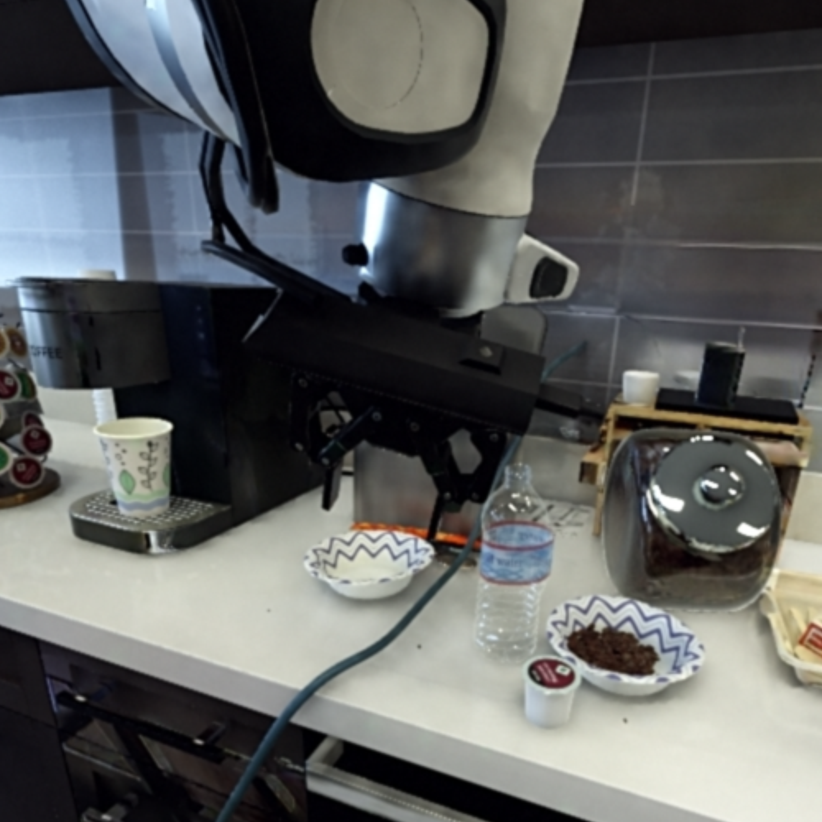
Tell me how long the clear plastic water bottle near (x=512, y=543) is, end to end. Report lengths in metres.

0.188 meters

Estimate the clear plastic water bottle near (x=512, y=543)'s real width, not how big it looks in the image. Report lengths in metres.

0.066 meters

